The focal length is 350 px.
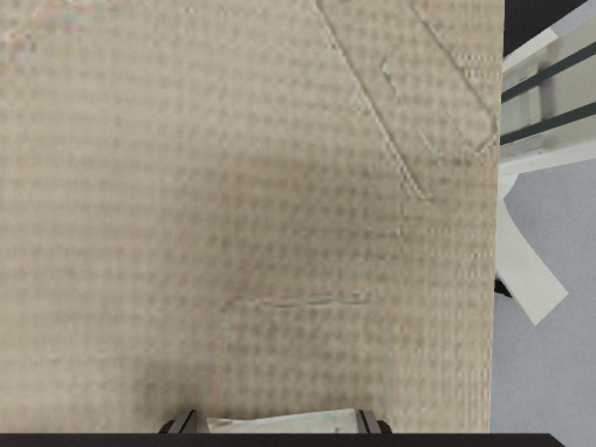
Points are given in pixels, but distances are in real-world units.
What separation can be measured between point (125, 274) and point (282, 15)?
16.4 centimetres

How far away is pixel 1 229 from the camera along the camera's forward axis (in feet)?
0.57

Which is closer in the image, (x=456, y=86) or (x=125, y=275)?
(x=125, y=275)

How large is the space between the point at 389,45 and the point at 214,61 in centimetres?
9.9

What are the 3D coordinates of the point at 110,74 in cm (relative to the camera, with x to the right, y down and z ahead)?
(-9.8, -7.8, 18.1)

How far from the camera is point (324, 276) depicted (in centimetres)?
19.3

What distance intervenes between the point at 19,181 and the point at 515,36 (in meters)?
0.69

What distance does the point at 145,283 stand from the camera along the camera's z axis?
182mm

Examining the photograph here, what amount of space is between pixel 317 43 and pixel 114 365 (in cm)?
20.5

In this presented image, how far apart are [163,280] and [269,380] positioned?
7.9 cm

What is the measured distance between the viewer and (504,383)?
3.073 feet

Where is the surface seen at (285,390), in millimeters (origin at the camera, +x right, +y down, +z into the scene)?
(-7, 91, 190)

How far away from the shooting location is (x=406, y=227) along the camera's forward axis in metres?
0.20

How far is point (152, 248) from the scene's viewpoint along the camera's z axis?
0.18 m

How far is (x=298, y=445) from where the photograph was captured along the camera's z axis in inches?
1.76

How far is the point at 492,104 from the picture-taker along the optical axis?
0.20 meters

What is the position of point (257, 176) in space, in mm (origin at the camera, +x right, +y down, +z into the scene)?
(-22, -26, 189)

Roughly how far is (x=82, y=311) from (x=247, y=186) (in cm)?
10.7

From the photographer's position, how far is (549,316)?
0.95m
